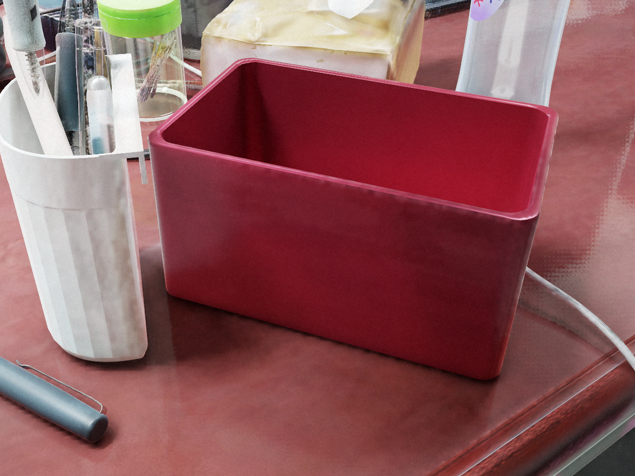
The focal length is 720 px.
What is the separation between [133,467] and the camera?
10.04 inches

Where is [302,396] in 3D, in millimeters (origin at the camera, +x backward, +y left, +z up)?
(-284, 6, -62)

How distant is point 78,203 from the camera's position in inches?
9.54

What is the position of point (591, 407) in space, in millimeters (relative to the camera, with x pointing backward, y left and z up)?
(-287, -108, -67)

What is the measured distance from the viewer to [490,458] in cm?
26.3

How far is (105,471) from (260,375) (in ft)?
0.229

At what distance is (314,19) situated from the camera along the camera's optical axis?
367mm

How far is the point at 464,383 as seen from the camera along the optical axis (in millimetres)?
292

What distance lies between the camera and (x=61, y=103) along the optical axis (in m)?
0.286

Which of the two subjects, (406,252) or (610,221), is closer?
(406,252)

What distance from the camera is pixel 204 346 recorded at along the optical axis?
0.999ft

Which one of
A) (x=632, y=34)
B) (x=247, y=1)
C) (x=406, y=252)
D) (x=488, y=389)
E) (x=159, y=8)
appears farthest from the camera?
(x=632, y=34)

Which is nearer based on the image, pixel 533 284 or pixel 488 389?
pixel 488 389

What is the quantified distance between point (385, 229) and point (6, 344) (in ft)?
0.547

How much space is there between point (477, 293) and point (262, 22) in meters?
0.185

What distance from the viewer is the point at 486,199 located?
0.351m

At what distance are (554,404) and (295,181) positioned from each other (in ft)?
0.438
